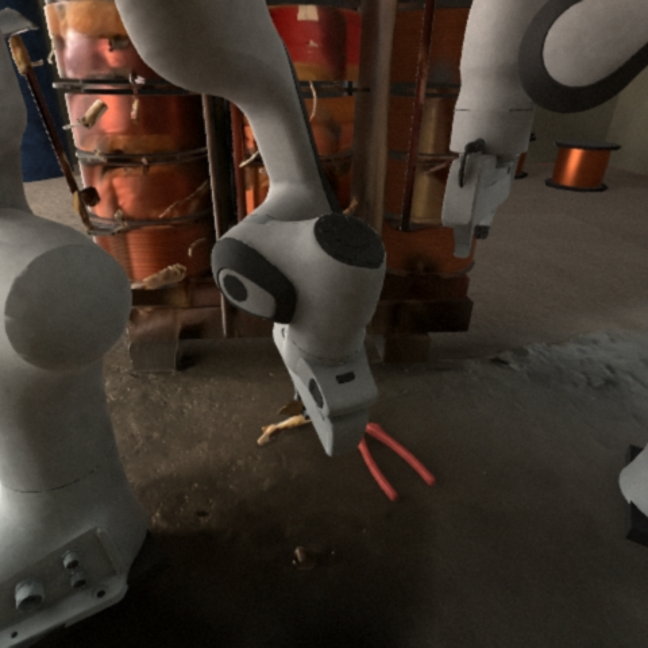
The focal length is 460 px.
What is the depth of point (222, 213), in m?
0.871
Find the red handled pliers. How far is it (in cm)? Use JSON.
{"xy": [429, 479], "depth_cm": 62.7}
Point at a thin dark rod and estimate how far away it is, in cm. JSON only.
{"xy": [27, 65], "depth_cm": 60.7}
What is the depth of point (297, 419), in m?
0.742
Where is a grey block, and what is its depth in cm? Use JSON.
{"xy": [145, 358], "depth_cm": 86.2}
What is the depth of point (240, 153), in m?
0.704
